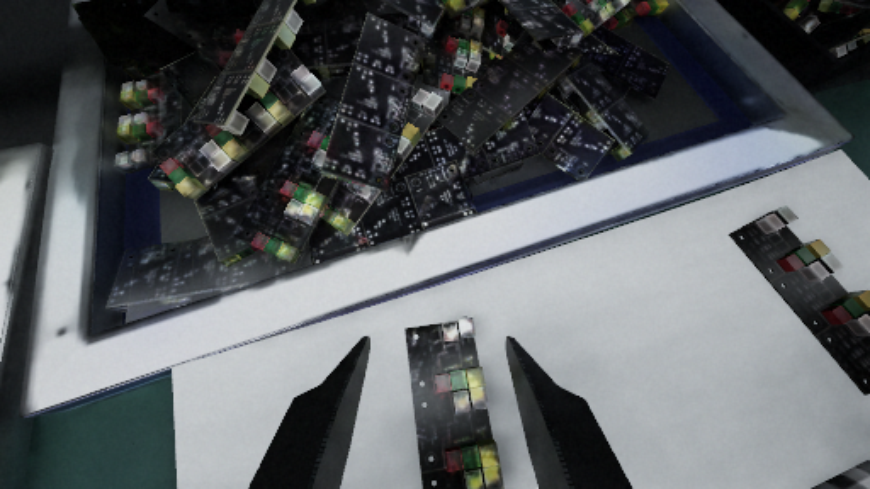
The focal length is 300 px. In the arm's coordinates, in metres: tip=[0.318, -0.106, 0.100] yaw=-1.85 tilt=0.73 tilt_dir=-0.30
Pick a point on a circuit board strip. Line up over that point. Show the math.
Circuit board strip: at (350, 143)
Going straight down, the gripper lands at: (435, 342)
Error right in the image ≈ -0.049 m
Error up in the image ≈ 0.111 m
Image right, in the arm's axes = (cos(yaw), sin(yaw)) = (cos(-1.85), sin(-1.85)) = (-0.276, -0.961)
Image up, in the arm's axes = (-sin(yaw), cos(yaw)) = (0.961, -0.276)
Move = error right * image right + error up * image up = -0.049 * (-0.276, -0.961) + 0.111 * (0.961, -0.276) = (0.120, 0.016) m
New position = tip + move = (0.318, -0.106) + (0.120, 0.016) = (0.438, -0.090) m
Length of the move = sqrt(0.120^2 + 0.016^2) = 0.121 m
Lined up to begin with (within 0.02 m)? 0.121 >= 0.02, so no
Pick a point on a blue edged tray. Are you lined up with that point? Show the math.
Blue edged tray: at (741, 136)
Going straight down, the gripper lands at: (435, 342)
Error right in the image ≈ 0.212 m
Error up in the image ≈ 0.134 m
Image right, in the arm's axes = (cos(yaw), sin(yaw)) = (cos(-1.85), sin(-1.85)) = (-0.276, -0.961)
Image up, in the arm's axes = (-sin(yaw), cos(yaw)) = (0.961, -0.276)
Move = error right * image right + error up * image up = 0.212 * (-0.276, -0.961) + 0.134 * (0.961, -0.276) = (0.070, -0.241) m
New position = tip + move = (0.318, -0.106) + (0.070, -0.241) = (0.388, -0.347) m
Length of the move = sqrt(0.070^2 + (-0.241)^2) = 0.251 m
Lined up (within 0.02 m)? 0.251 >= 0.02, so no
